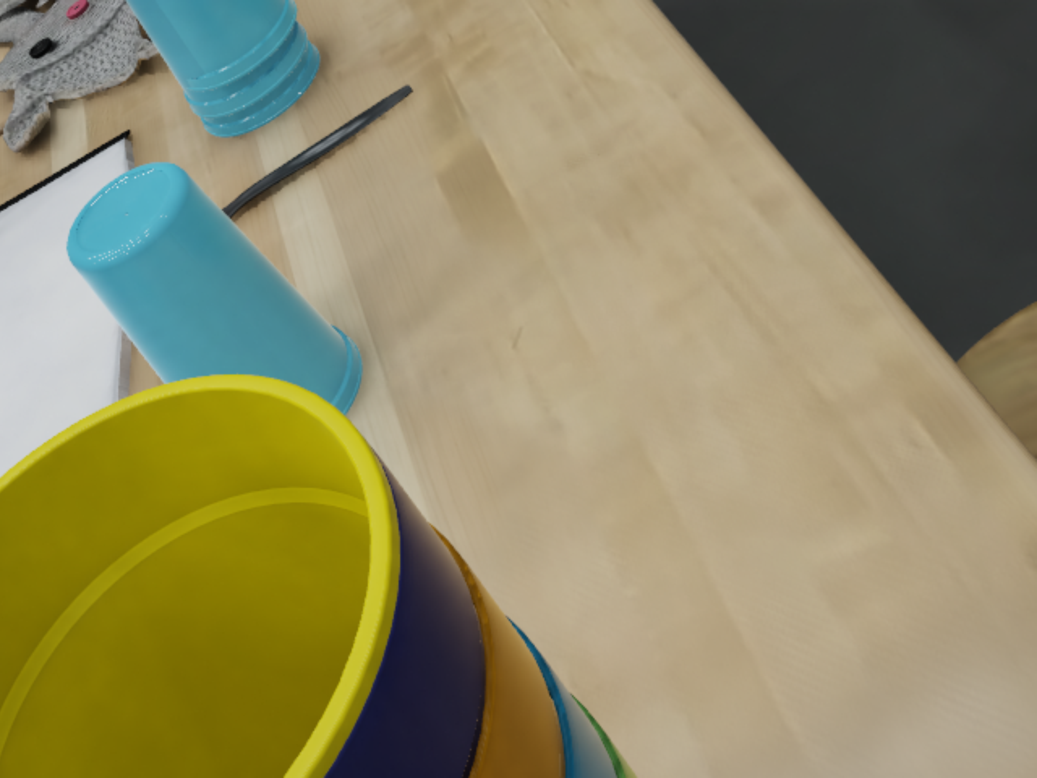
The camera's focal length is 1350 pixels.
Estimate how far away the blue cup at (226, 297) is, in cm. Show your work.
Physical size ≈ 6.1 cm
Edge pixels: (153, 370), (267, 258)
Apparent size = sqrt((267 - 153)^2 + (370 - 258)^2) = 160 px
Distance = focal length * physical size / apparent size = 1350 * 6.1 / 160 = 51.5 cm
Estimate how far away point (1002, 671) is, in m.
0.355
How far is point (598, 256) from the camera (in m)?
0.532
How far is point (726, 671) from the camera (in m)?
0.393
